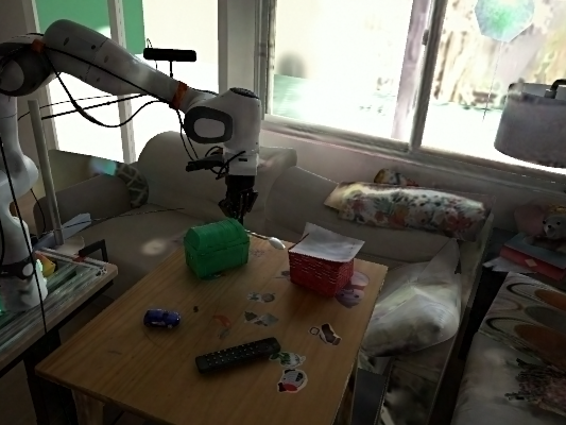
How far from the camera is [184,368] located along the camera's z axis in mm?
816

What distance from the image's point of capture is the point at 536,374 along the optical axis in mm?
1534

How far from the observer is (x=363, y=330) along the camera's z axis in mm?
932

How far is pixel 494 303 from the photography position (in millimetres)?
1686

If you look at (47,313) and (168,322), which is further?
(47,313)

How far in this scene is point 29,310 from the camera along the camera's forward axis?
1.266 m

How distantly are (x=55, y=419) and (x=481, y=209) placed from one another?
5.677 feet

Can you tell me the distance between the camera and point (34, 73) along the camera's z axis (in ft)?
3.072

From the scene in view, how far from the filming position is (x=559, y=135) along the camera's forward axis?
167.9 cm

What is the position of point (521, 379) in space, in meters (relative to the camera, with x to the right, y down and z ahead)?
(0.779, 0.546, 1.515)

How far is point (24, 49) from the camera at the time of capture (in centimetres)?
91.6

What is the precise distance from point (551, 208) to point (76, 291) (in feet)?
6.294

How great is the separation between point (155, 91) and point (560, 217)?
1733 mm

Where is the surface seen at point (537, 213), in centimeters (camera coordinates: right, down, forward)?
(113.4, 0.3, 206.7)

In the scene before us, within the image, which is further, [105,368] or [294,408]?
[105,368]

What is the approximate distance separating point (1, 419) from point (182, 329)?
135.7cm

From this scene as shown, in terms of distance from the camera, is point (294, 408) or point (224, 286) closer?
point (294, 408)
